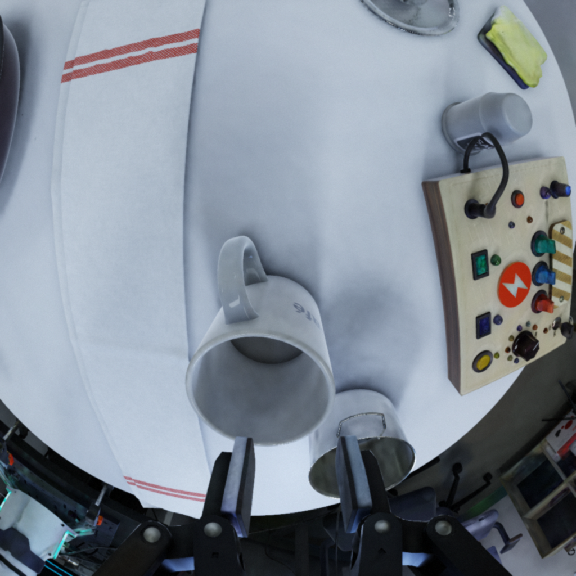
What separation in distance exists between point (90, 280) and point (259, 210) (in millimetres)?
168

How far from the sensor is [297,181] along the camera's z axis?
0.205m

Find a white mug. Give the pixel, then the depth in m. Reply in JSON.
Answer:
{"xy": [284, 380], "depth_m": 0.219}

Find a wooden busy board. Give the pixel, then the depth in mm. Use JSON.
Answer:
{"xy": [501, 257], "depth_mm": 189}

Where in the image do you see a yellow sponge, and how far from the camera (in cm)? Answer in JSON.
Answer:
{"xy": [525, 71], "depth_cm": 14.6}

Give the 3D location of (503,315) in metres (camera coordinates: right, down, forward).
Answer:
(0.185, 0.024, 0.204)

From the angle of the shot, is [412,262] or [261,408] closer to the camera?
[261,408]

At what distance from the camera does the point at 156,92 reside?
178mm

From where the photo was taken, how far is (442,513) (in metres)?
0.895

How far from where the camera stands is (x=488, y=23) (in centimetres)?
14.4

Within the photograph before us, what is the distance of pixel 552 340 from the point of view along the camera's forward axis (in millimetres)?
213

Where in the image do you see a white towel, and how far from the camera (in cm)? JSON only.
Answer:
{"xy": [133, 224], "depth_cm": 21.1}

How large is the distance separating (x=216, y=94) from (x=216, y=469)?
9.18 inches

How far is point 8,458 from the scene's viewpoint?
0.292 meters

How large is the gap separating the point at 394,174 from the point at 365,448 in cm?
27.3

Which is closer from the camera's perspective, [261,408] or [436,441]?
[261,408]

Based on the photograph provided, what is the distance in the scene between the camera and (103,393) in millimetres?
268

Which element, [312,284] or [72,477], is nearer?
[312,284]

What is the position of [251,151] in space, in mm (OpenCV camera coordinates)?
(-27, -100, 198)

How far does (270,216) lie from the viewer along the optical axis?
0.699 feet

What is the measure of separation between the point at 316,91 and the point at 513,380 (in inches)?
14.21

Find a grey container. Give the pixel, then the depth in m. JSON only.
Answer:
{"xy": [505, 119], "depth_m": 0.121}
